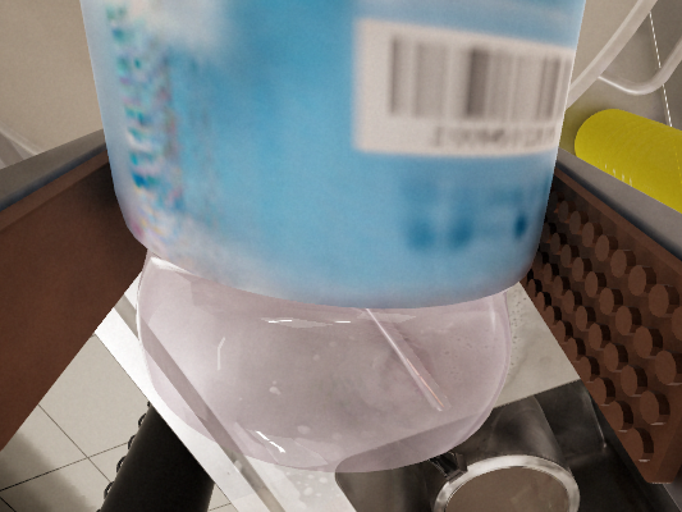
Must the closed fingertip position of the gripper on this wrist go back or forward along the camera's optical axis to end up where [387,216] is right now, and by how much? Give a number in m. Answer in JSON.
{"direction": "back", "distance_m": 0.046}

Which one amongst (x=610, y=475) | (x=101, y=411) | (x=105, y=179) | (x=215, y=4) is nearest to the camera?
(x=215, y=4)

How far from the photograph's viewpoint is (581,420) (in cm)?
100.7

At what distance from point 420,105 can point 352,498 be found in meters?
0.716

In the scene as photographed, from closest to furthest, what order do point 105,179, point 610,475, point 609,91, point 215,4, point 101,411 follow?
point 215,4, point 105,179, point 609,91, point 610,475, point 101,411

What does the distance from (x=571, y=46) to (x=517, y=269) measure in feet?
0.093

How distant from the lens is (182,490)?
2.578 feet

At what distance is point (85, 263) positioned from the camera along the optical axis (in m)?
0.065

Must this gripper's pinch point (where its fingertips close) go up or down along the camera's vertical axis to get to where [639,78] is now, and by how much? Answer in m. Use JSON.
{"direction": "up", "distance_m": 0.140}

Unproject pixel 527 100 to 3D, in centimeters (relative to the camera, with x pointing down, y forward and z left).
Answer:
(-1.7, 5.8, -2.1)

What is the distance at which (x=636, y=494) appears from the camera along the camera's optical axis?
3.060ft

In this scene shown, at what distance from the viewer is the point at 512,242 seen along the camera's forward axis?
0.208 ft

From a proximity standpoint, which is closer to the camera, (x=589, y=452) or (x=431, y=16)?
(x=431, y=16)

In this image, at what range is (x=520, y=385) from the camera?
0.590 metres

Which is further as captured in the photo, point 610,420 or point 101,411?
point 101,411

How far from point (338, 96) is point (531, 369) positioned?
1.939 feet

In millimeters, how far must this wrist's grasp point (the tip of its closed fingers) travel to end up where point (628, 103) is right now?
452

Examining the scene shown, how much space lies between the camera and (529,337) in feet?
1.840

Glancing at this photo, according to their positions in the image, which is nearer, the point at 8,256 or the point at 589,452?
the point at 8,256

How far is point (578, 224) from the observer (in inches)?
2.59

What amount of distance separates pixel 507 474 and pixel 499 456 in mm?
283

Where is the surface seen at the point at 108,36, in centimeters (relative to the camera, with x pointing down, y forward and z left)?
(-2.3, 5.3, 2.4)

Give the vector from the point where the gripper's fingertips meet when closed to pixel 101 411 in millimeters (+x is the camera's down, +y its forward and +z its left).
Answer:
(549, 1675, 823)

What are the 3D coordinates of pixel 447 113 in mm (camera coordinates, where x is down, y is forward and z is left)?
(-14, 52, -11)

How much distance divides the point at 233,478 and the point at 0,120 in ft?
1.682

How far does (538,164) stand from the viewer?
6.3cm
